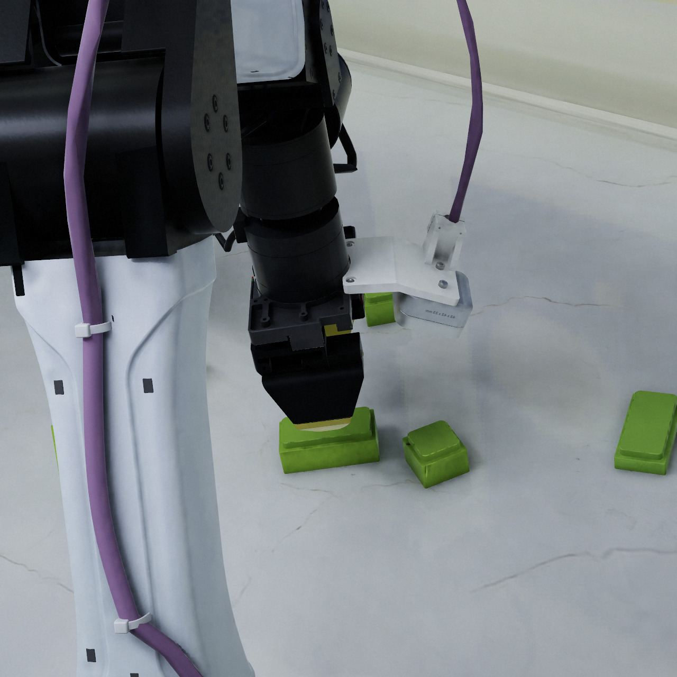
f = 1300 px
Next: depth of pixel (x=63, y=573) minus depth of pixel (x=112, y=414). I need it in mm. 359
Next: depth of pixel (x=588, y=261) minus depth of pixel (x=621, y=413). I need it in mm. 145
i need the depth for the long green toy brick seen at (x=651, y=436)
I need it in mm. 808
Tell me the distance from the viewpoint to pixel (x=345, y=97). I need it in mm. 785
Less than 320 mm from the camera: is that where pixel (x=341, y=572) is? Reply YES or NO. NO.
Give the depth of pixel (x=597, y=131) relative to the camera. I need it in mm. 1155
Say how far the long green toy brick seen at (x=651, y=436) is from pixel (x=341, y=572). I need it in mm. 211
